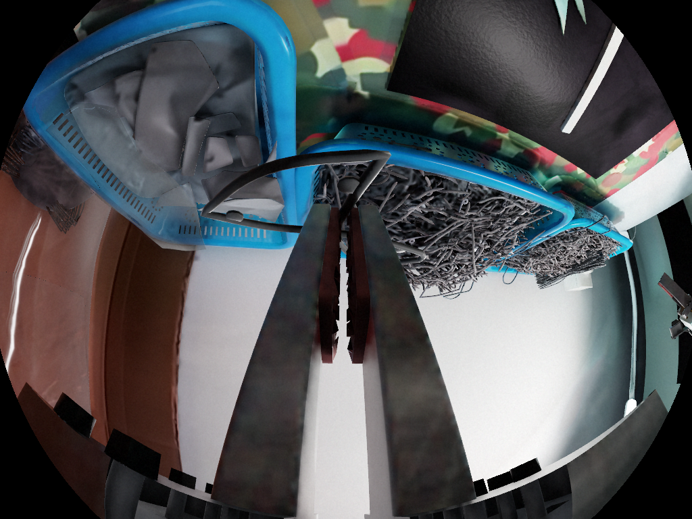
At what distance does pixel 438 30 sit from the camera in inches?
3.76

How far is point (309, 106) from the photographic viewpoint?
16.8 centimetres

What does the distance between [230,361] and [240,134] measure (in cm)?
27.4

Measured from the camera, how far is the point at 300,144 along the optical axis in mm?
211

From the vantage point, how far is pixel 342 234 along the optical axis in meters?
0.080

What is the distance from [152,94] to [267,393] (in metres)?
0.191

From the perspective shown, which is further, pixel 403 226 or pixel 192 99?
pixel 403 226

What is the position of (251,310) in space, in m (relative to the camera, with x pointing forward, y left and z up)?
(0.307, 0.127, -0.068)

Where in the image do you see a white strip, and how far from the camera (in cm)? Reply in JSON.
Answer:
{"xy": [572, 120], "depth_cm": 12.5}

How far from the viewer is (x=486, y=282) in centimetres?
37.7

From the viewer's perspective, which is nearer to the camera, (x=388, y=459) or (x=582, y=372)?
(x=388, y=459)

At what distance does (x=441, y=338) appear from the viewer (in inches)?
13.30

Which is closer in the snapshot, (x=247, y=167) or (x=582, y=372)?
(x=247, y=167)

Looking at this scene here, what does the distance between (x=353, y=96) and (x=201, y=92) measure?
0.109m

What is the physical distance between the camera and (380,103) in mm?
164

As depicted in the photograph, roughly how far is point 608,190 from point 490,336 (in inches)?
12.16

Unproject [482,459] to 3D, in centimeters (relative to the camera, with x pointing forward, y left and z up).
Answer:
(28.6, -24.1, -35.4)

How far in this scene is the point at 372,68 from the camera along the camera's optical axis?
133 mm
